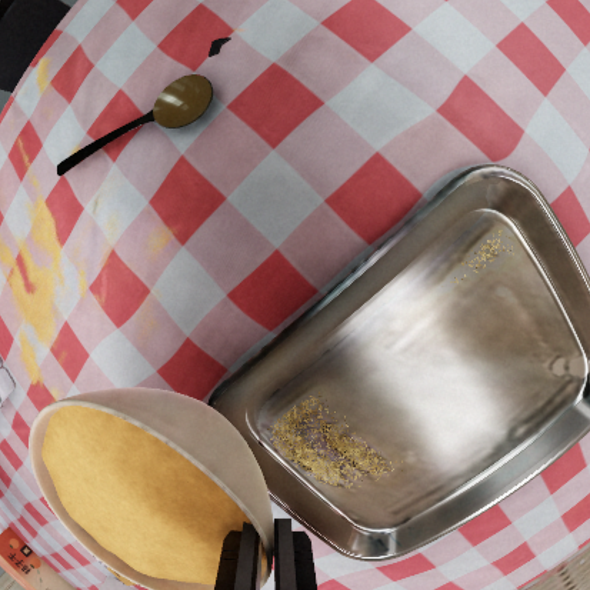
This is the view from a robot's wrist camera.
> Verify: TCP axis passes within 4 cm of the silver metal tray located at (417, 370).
No
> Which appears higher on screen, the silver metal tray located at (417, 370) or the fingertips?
The silver metal tray located at (417, 370)
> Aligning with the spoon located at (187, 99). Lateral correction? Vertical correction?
Left 5.1 cm, up 20.3 cm
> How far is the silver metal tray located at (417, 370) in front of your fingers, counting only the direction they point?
8.6 cm
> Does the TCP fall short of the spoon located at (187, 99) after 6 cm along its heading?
Yes
